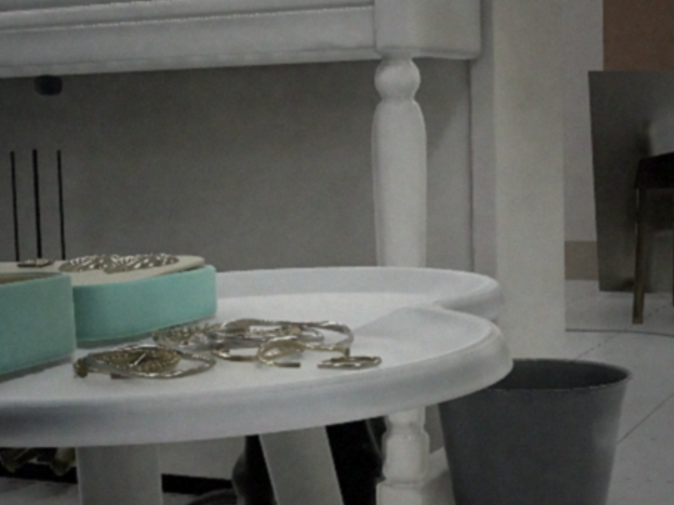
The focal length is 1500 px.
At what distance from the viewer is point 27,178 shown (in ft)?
7.538

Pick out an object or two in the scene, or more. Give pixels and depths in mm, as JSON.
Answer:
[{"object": "dark grey waste bin", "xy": [532, 480], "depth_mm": 1699}, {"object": "silver fan earring", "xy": [144, 262], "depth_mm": 598}]

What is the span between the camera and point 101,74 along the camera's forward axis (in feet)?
7.301

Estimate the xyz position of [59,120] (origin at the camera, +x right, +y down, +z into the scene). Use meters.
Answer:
(-0.418, -0.199, 2.263)

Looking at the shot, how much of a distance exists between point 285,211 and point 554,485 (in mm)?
616

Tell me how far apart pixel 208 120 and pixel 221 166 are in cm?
6.9

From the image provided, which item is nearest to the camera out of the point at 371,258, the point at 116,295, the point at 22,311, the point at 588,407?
the point at 22,311

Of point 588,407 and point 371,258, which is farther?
point 371,258

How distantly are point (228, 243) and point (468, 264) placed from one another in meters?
0.366

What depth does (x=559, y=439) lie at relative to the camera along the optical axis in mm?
1690

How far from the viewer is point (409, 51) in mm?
1738

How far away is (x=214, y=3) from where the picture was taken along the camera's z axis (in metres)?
1.843

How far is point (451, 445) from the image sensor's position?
5.767ft

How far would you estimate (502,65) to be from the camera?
199.1 cm

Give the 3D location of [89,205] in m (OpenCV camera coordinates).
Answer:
(-0.372, -0.071, 2.254)

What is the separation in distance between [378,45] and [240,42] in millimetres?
185

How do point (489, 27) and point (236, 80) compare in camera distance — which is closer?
point (489, 27)

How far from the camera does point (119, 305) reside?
0.545 meters
